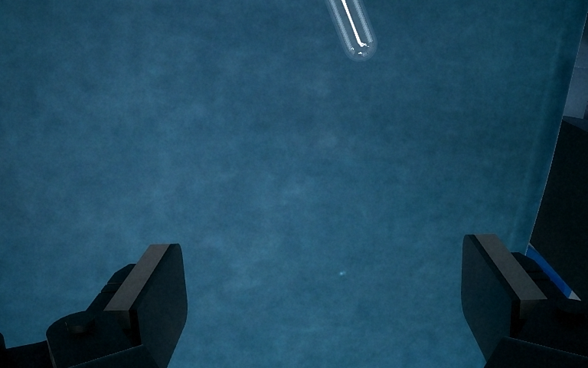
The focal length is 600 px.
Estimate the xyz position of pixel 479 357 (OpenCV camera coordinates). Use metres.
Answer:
(0.127, 0.119, 0.411)

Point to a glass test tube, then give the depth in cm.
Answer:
(356, 41), 33.3 cm

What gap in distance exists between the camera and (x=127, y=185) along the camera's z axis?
1.255 feet

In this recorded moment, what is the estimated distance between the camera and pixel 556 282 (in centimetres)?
99.1

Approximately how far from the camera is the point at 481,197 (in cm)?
37.8

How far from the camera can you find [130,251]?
396mm

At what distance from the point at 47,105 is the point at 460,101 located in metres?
0.252

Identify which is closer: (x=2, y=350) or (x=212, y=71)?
(x=2, y=350)

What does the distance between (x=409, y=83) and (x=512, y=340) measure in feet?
0.935

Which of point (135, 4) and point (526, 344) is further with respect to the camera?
point (135, 4)

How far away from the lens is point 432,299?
15.73 inches

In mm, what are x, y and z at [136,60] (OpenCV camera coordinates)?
(-94, -74, 359)

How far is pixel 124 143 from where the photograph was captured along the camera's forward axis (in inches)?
14.74

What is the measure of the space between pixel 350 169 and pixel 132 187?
0.455 feet

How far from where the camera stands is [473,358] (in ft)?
1.351

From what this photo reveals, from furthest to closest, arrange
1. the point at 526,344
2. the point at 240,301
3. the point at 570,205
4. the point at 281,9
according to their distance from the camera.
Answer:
the point at 570,205 → the point at 240,301 → the point at 281,9 → the point at 526,344

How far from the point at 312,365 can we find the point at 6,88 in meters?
0.268

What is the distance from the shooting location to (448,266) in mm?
392
